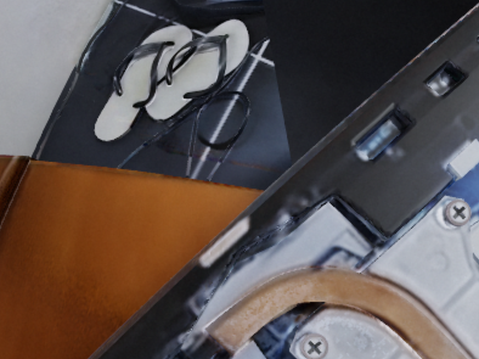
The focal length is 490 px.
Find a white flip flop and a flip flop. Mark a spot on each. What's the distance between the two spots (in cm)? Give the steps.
White flip flop: pixel (140, 63), depth ~ 96.3 cm
Flip flop: pixel (207, 60), depth ~ 96.0 cm
Offset across the image ~ 14.8 cm
Depth offset = 96.3 - 96.0 = 0.3 cm
Distance = sqrt(offset across the image**2 + depth offset**2) = sqrt(14.8**2 + 0.3**2) = 14.8 cm
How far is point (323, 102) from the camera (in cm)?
38.5
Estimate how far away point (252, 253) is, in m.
0.116
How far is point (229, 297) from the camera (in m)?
0.109
